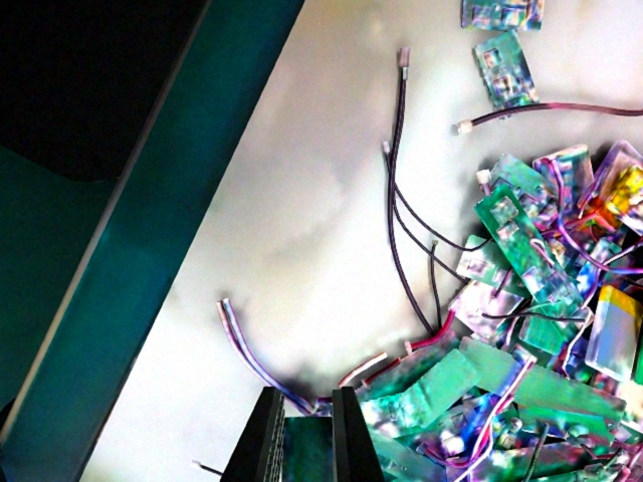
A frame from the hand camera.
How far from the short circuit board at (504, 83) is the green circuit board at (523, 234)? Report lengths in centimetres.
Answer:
6.2 cm
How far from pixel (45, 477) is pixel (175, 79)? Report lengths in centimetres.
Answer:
18.8 cm
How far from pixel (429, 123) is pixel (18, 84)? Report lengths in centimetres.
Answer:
45.8 cm
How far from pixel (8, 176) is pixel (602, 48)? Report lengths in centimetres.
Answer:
97.6 cm
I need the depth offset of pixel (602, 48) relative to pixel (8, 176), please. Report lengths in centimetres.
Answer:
-68.0 cm
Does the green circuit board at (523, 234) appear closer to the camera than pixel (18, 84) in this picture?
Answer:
yes
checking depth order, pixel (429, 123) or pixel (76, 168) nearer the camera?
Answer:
pixel (429, 123)
